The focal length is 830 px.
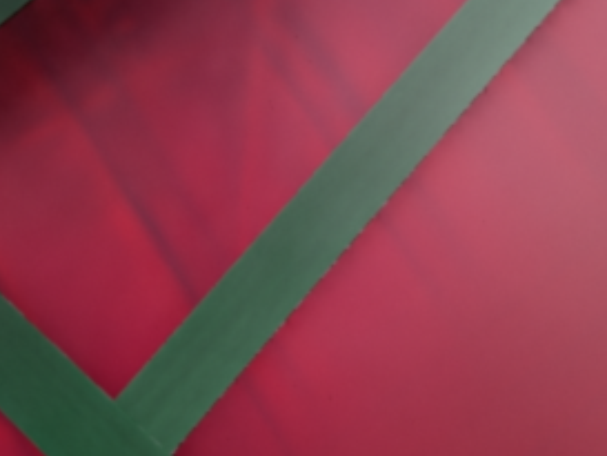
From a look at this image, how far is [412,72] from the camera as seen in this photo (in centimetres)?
17.3

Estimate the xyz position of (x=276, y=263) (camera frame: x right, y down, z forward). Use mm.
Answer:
(-5, 7, 163)

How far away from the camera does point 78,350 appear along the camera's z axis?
163 mm

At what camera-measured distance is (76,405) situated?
6.17 inches

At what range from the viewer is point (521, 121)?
16.9 cm

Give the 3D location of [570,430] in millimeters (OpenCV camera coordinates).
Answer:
(50, 38, 149)

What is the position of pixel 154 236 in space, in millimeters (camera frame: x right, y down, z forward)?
(-30, 2, 169)

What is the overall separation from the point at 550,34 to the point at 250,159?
69 mm

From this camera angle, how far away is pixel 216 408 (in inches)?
6.16

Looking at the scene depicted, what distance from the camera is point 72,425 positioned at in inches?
6.12

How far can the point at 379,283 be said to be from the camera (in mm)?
161

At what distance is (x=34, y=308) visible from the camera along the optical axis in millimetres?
166

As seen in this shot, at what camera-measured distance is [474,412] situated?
5.96 inches
